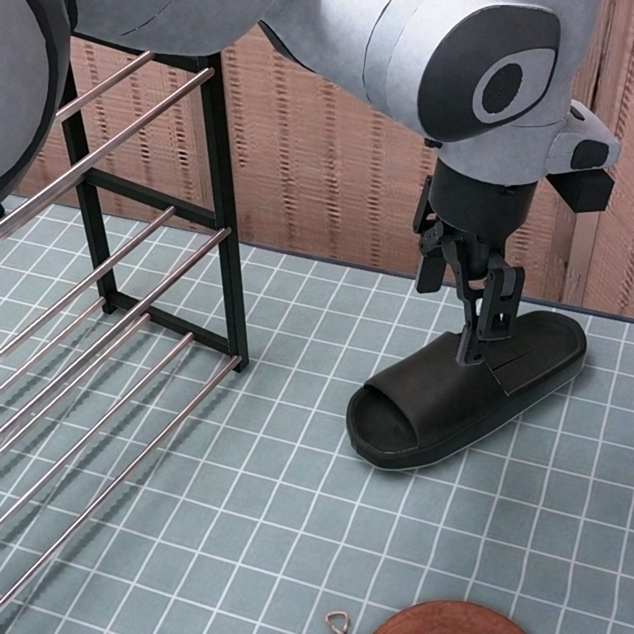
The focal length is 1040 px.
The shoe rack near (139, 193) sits 99 cm from the camera.
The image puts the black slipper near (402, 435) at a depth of 97 cm.
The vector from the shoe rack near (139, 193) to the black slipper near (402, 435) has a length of 34 cm.
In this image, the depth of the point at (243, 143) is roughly 125 cm.
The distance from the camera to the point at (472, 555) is 90 cm.
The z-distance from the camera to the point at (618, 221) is 123 cm.
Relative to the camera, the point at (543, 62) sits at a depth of 63 cm.
